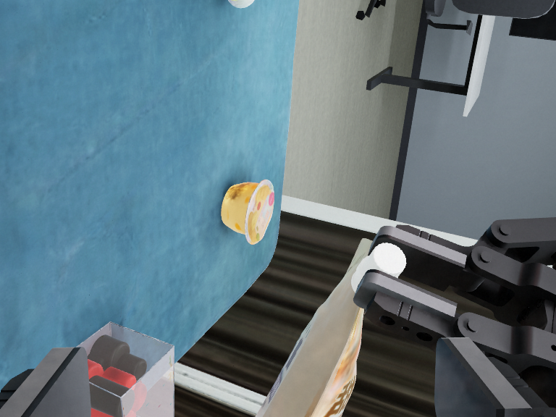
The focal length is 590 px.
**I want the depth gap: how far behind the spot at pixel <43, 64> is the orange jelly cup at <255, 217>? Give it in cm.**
Looks like 34.1 cm.

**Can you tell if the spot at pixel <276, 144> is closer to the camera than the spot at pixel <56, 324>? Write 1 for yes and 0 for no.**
0

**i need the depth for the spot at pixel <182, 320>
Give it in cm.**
About 76.7 cm from the camera.

